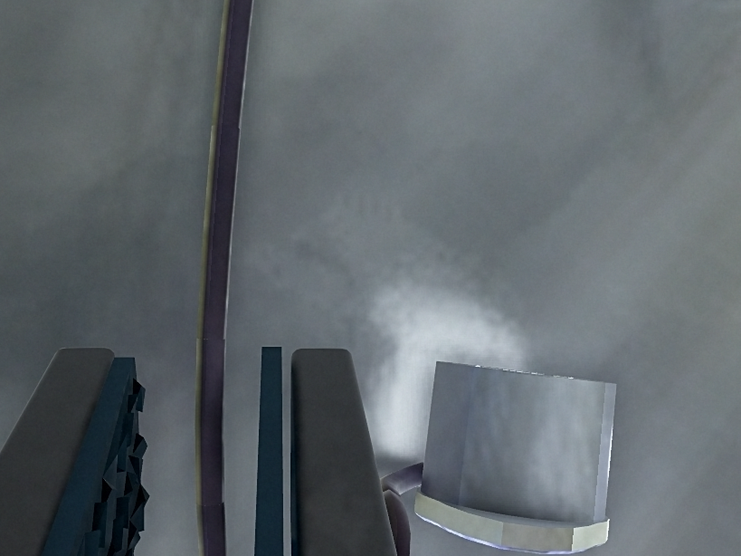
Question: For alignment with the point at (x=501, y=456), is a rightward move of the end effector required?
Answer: Yep

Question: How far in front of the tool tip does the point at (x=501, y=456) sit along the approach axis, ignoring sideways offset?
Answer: Looks like 13 millimeters.

